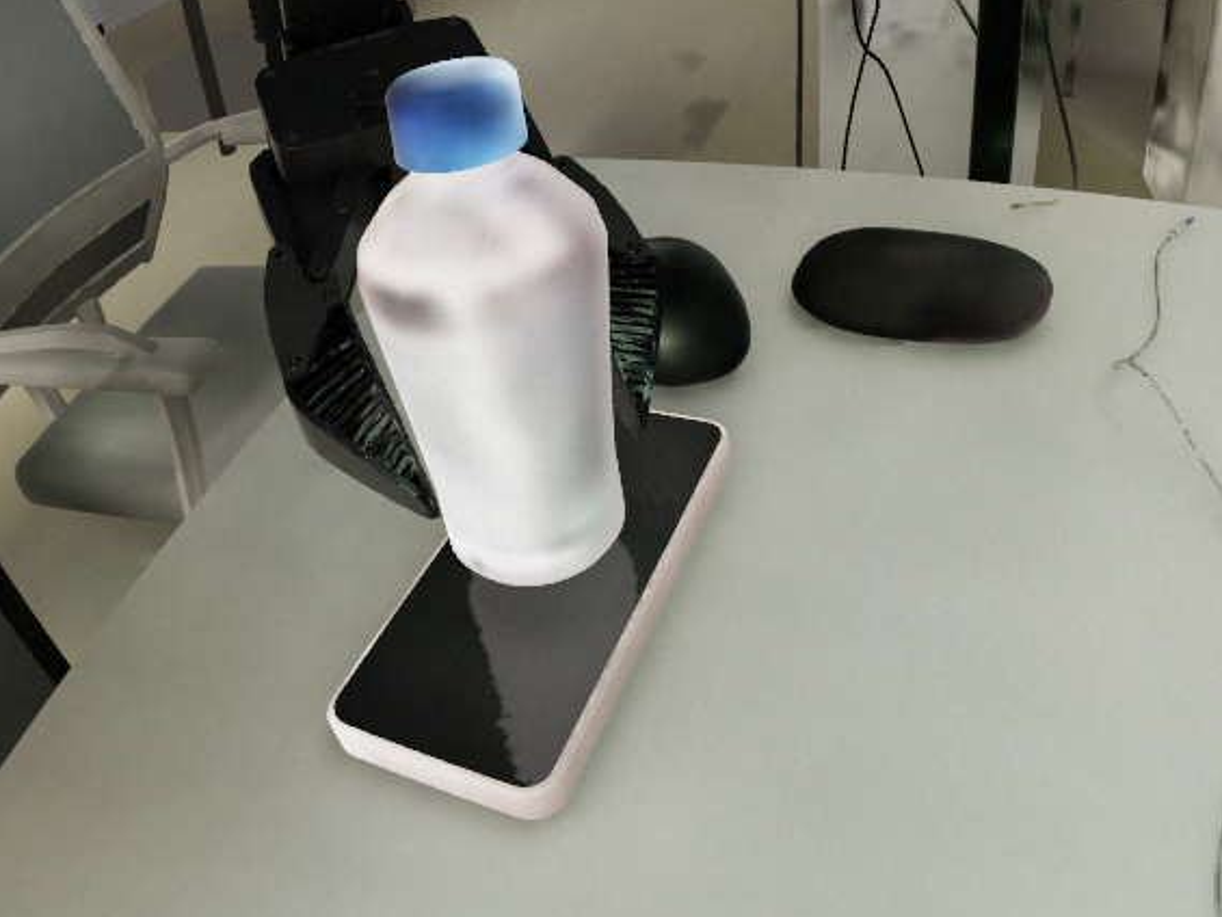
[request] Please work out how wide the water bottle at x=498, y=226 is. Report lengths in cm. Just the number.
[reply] 5.9
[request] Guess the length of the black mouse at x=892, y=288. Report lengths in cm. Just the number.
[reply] 11.6
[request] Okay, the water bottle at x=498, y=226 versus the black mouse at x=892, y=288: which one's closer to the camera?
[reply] water bottle
